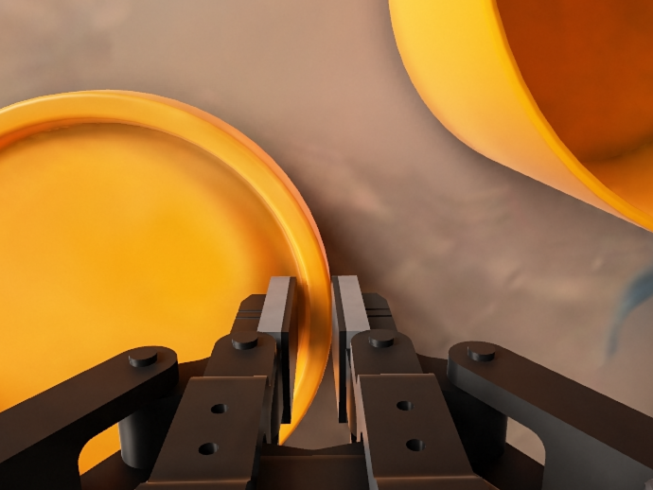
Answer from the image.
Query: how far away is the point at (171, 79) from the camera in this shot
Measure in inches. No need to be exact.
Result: 7in
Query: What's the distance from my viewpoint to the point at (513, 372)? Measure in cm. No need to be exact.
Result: 10cm
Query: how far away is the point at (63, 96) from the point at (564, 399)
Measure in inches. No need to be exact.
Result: 5in
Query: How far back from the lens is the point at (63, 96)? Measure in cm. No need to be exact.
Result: 13cm
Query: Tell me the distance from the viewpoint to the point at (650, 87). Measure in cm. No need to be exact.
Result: 17cm
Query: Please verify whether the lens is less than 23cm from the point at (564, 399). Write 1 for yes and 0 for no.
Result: 1
